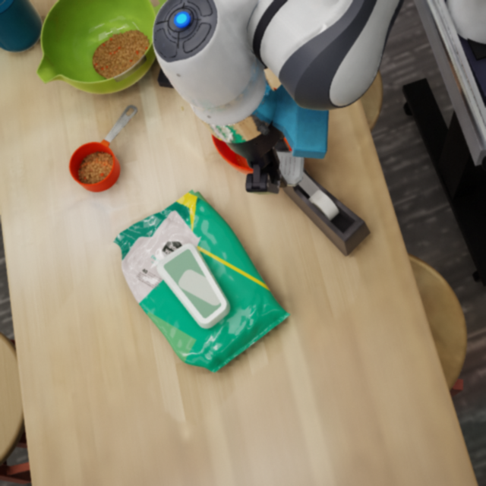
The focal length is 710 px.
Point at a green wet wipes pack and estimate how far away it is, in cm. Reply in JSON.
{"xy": [181, 298], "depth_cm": 101.3}
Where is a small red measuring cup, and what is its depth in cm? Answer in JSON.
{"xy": [96, 172], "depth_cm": 113.8}
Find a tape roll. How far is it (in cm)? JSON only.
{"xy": [330, 213], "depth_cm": 102.1}
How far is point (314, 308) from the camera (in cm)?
103.5
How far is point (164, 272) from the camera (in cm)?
103.3
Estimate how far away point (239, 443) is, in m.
0.99
